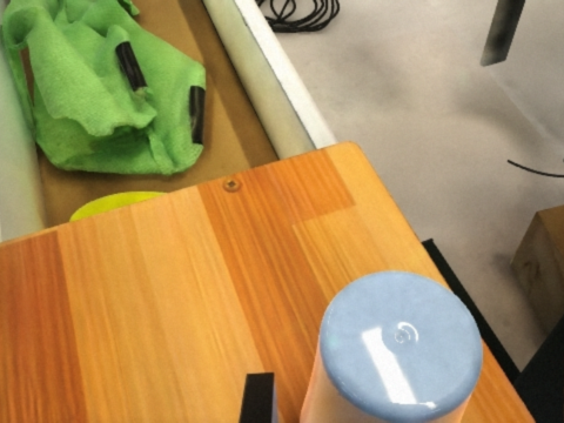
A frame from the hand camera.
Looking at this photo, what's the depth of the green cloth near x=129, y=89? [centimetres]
About 39.5 cm.

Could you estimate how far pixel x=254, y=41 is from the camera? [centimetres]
About 34.5 cm.

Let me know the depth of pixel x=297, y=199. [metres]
About 0.249 m.

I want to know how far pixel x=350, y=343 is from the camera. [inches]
About 5.3 in.

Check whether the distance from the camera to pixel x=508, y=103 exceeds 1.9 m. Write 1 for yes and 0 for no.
0

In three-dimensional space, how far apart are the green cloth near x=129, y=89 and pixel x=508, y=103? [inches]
About 35.7 in.

